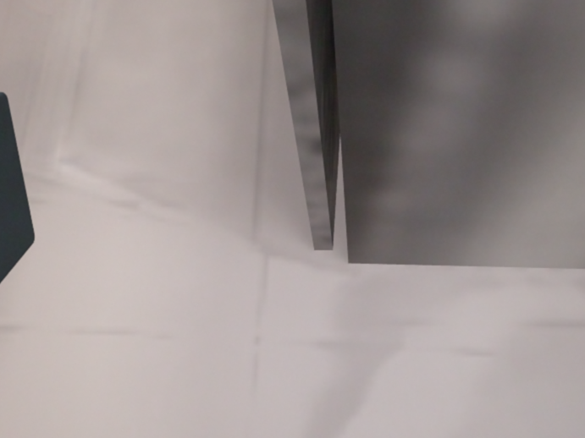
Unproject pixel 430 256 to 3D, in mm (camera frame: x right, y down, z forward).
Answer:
(141, 38, 830)

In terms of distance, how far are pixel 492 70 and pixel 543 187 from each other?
18.5 centimetres

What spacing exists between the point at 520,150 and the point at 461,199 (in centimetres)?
9.6

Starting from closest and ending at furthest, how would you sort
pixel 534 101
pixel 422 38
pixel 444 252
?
pixel 422 38, pixel 534 101, pixel 444 252

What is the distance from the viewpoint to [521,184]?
663 mm

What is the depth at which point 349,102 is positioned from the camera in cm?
56.0

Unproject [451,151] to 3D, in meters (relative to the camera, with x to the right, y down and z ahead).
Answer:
(0.121, -0.051, 0.617)

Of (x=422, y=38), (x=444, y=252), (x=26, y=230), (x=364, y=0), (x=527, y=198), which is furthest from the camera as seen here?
(x=444, y=252)

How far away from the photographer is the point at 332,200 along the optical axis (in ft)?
2.704

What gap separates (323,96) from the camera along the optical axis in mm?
655

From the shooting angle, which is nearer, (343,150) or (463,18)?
(463,18)

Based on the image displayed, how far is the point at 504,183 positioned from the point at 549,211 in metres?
0.074

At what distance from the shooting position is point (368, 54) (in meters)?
0.505

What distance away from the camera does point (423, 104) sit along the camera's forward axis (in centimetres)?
55.6

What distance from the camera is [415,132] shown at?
59.3 cm

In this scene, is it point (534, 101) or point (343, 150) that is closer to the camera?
point (534, 101)

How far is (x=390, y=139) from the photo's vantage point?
0.605 m

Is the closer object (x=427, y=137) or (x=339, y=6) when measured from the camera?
(x=339, y=6)

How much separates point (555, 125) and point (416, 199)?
0.159 metres

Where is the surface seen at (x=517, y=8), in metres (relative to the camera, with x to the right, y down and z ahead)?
(0.127, -0.119, 0.456)

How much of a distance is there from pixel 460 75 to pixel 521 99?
0.052 m

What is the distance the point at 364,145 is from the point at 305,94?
6.6 centimetres

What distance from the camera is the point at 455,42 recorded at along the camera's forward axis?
1.603 ft
